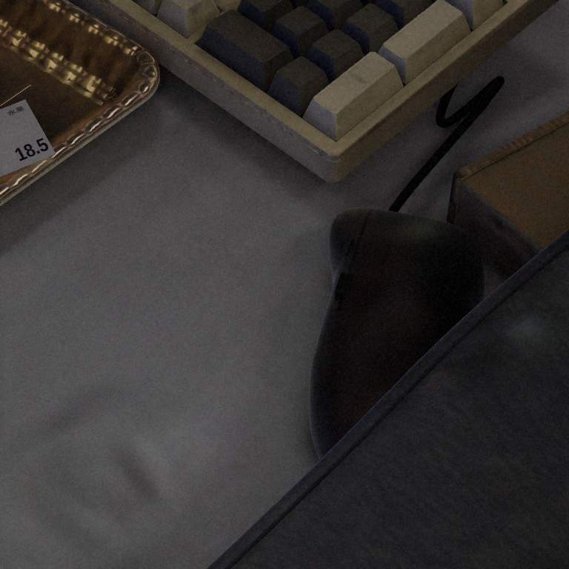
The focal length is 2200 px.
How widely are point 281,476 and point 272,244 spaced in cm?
11.1

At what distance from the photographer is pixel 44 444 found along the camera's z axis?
0.76 metres

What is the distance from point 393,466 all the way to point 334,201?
23.6 cm

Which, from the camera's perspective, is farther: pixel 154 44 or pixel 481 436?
pixel 154 44

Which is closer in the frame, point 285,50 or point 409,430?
point 409,430

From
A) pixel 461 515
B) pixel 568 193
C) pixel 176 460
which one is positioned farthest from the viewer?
pixel 568 193

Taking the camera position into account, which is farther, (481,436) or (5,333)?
(5,333)

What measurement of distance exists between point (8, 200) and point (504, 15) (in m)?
0.20

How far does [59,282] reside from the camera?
0.81 metres

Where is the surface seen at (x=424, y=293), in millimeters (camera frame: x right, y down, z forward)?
(48, 3, 754)

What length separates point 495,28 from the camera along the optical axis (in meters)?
0.85

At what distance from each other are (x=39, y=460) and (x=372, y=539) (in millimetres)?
176

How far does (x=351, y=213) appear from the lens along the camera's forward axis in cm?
80.2

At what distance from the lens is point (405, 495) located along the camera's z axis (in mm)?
619

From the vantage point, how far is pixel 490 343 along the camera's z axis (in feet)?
2.13

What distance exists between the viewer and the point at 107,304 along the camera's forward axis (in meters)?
0.80

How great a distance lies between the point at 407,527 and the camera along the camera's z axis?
24.19 inches

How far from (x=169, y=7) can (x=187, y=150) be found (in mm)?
56

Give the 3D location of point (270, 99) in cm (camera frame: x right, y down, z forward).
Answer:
(-0.5, -7.0, 83.6)

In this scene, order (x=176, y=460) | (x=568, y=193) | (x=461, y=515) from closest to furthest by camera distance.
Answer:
(x=461, y=515), (x=176, y=460), (x=568, y=193)

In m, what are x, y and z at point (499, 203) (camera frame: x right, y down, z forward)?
(0.079, -0.030, 0.809)

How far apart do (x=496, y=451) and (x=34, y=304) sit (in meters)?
0.23

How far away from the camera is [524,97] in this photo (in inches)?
35.12
